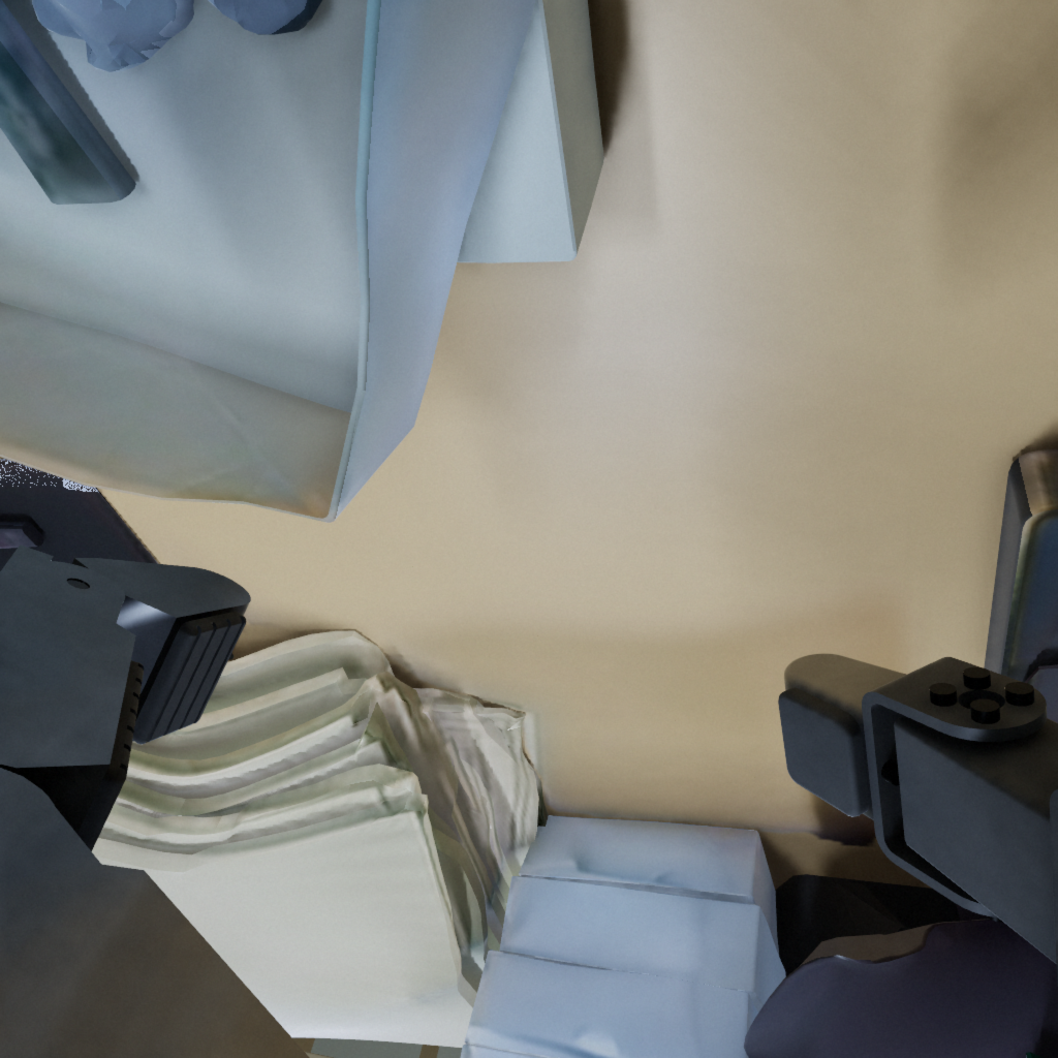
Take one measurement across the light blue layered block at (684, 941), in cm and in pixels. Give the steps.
Actual size ≈ 14.9 cm
Edge pixels: (507, 899), (781, 964)
Size in the image = sqrt((781 - 507)^2 + (964 - 899)^2) = 282 px
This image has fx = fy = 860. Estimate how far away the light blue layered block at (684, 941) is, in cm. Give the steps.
Depth = focal length * actual size / size in the image = 860 * 14.9 / 282 = 45.4 cm
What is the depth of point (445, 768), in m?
0.412
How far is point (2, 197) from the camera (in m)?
0.188
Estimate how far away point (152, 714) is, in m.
0.129
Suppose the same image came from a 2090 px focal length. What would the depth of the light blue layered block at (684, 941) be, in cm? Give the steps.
Depth = focal length * actual size / size in the image = 2090 * 14.9 / 282 = 110.4 cm
